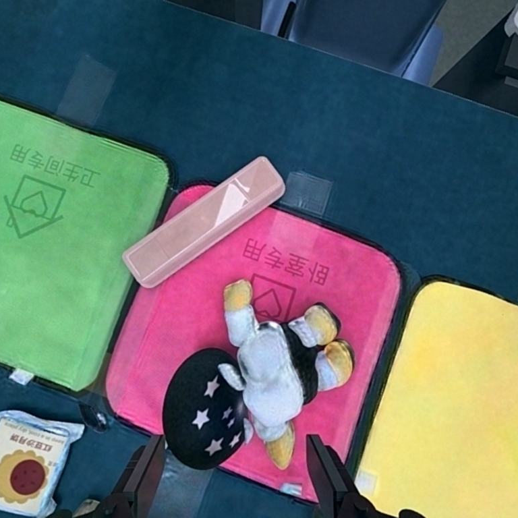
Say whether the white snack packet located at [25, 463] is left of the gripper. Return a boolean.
true
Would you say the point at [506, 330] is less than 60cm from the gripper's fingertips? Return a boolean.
true
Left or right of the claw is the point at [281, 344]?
right
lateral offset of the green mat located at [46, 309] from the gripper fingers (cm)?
22.2cm left
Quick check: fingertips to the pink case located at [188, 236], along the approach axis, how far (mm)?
86mm
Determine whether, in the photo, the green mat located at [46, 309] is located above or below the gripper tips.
above
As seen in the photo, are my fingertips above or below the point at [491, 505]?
above
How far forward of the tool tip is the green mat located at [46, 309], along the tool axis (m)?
0.115m
